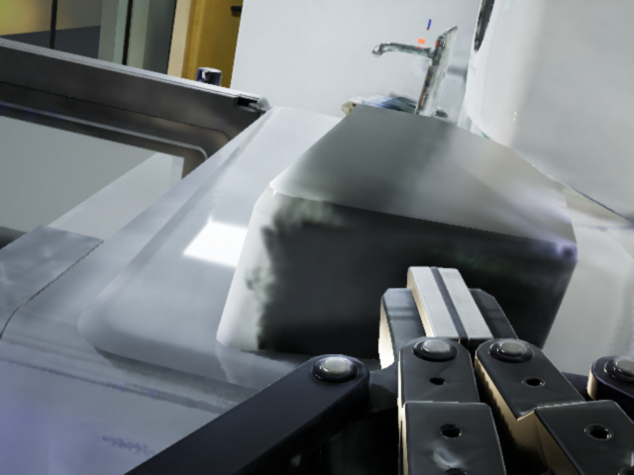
how much deeper in the frame is the point at (272,358) than the point at (298,412)
a. 0.064 m
b. 0.112 m
Answer: b
how much deeper in the frame is the point at (365,75) than the point at (95,384)
a. 3.124 m
b. 6.256 m
c. 1.560 m
Answer: c
What's the range from the camera to the point at (270,241)?
a. 1.104 m
b. 0.364 m
c. 0.634 m
d. 0.209 m
Answer: d
I'd like the distance from the camera to the point at (397,190).
a. 0.114 m
b. 0.079 m
c. 0.164 m
d. 0.237 m
Answer: d
Camera distance of the point at (188,427)?
a. 0.423 m
b. 0.107 m
c. 0.213 m
Answer: c
Compute the norm of the vector from the point at (95,384) to the point at (397,190).
a. 0.297 m
b. 0.112 m
c. 0.182 m
d. 0.485 m
Answer: b
